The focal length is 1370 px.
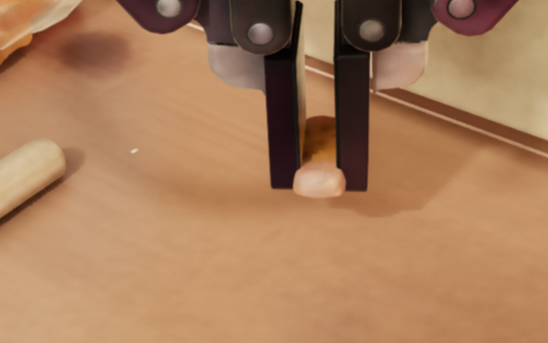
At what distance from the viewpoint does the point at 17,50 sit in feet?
1.351

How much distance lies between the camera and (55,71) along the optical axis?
0.399 metres

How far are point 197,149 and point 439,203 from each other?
6.6 centimetres

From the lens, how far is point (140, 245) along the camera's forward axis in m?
0.321

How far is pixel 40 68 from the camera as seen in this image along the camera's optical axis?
401 millimetres

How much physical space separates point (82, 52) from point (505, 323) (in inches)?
6.77

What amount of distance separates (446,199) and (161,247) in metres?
0.071

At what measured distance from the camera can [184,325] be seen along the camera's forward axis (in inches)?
11.60

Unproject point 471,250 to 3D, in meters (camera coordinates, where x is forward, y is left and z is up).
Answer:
(0.318, -0.046, -0.018)

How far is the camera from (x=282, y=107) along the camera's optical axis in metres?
0.286

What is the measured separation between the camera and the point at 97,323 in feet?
0.970

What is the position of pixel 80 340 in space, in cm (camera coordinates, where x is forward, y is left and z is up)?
(29.1, 4.1, -3.6)

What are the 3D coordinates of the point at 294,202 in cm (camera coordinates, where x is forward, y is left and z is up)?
(33.6, -0.5, -0.8)

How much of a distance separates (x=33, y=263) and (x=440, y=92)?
0.122 m

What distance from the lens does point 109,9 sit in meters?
0.436

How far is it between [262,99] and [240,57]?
101 millimetres

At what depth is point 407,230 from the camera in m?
0.325
